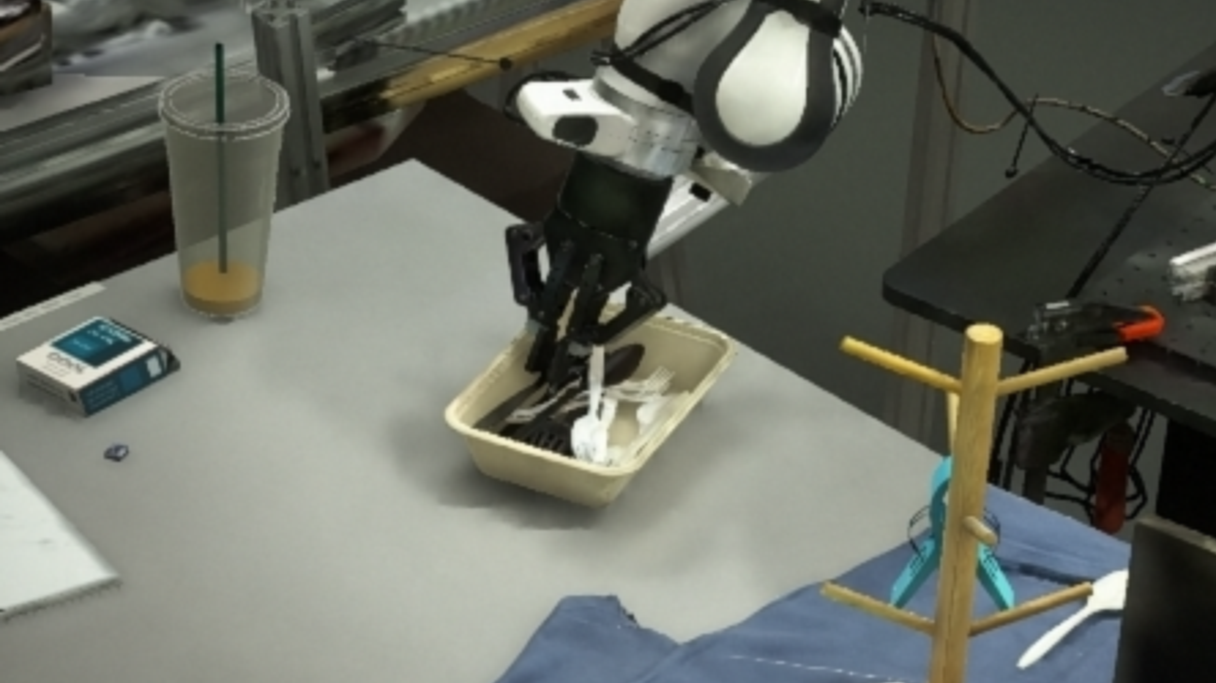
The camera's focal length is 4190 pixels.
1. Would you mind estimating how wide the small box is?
About 10 cm
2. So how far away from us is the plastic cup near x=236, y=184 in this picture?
About 312 cm
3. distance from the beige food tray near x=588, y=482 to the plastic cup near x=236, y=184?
About 38 cm
